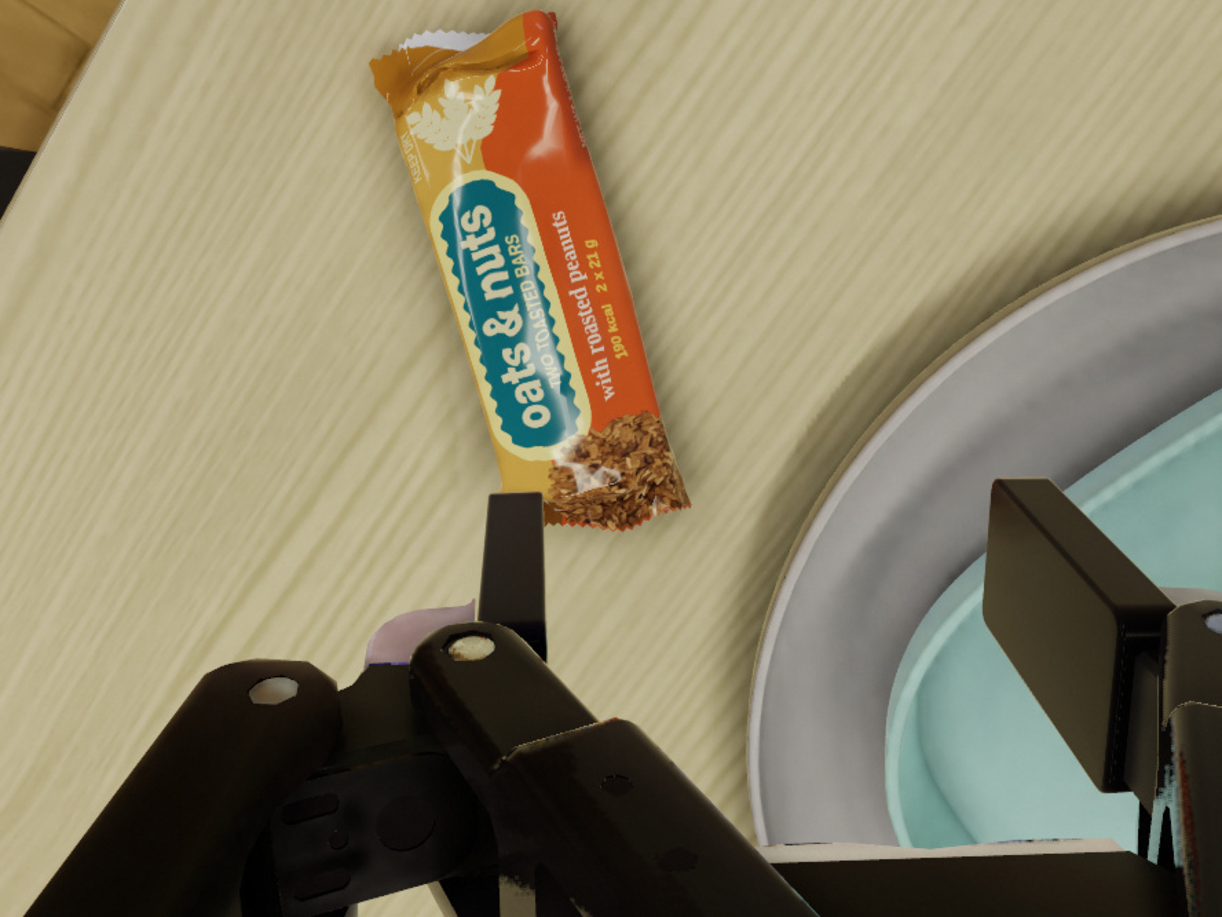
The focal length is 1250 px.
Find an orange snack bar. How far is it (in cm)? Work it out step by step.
Position in the image: (556, 238)
Edges: (460, 33), (596, 525)
Apparent size = sqrt((596 - 460)^2 + (525 - 33)^2) = 510 px
Actual size: about 11.5 cm
Distance = focal length * actual size / apparent size = 1250 * 11.5 / 510 = 28.2 cm
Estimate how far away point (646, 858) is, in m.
0.085
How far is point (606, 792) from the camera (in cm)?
9.2
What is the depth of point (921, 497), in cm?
30.6
